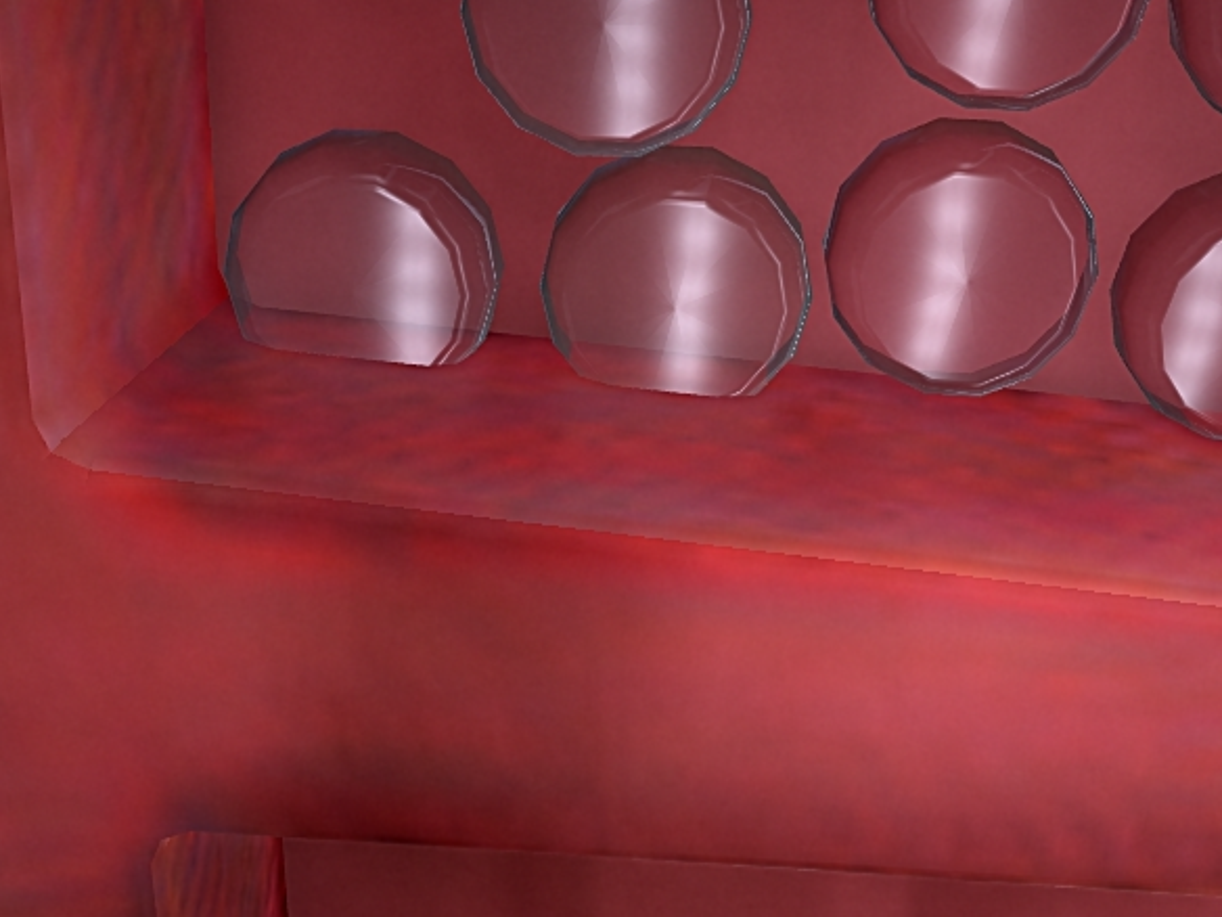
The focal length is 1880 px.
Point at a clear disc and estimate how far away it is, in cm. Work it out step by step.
Position in the image: (681, 239)
Endpoints: (548, 253), (809, 282)
Apparent size = sqrt((809 - 548)^2 + (282 - 253)^2) = 263 px
True size ≈ 1.4 cm
Distance = focal length * true size / apparent size = 1880 * 1.4 / 263 = 10.0 cm
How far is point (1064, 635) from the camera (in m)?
0.086
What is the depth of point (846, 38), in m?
0.097
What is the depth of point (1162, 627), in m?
0.086
